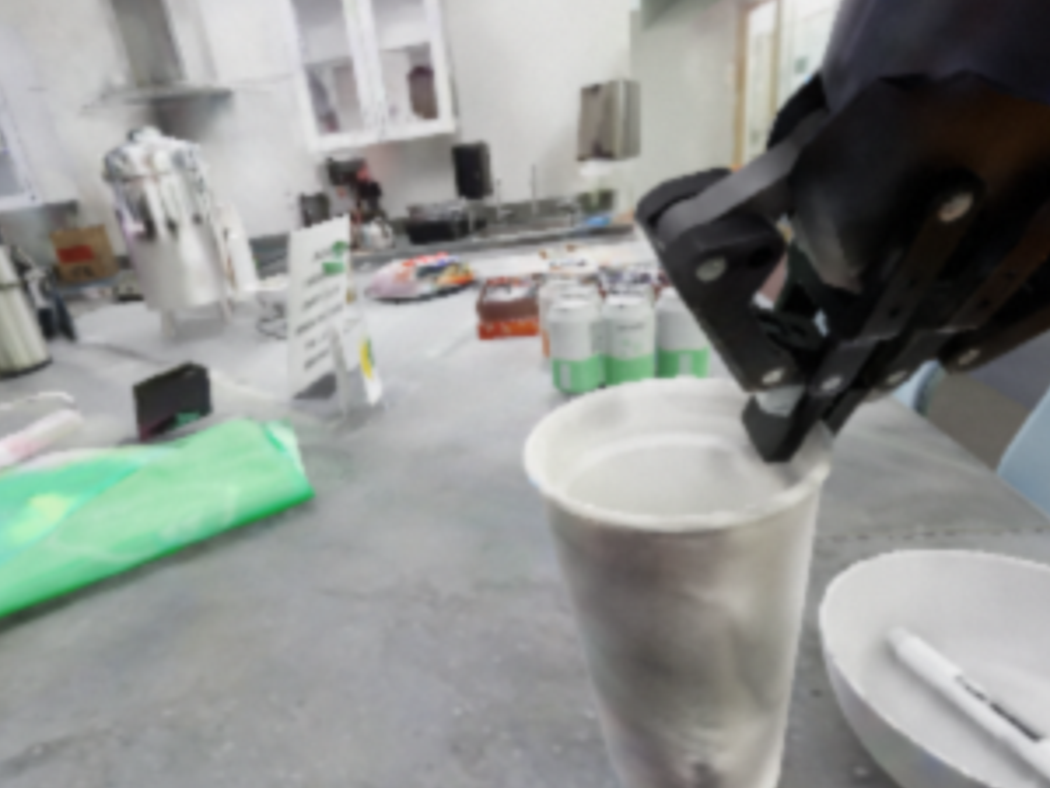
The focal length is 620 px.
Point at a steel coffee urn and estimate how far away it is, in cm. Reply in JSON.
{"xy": [148, 190], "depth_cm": 134.3}
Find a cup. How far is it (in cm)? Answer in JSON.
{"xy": [708, 730], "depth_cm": 19.9}
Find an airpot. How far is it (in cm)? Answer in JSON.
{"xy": [1, 299], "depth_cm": 130.3}
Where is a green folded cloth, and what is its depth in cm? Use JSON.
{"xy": [138, 488], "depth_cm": 67.9}
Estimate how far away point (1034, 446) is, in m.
0.921
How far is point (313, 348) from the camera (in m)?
1.007
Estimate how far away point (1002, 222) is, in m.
0.131
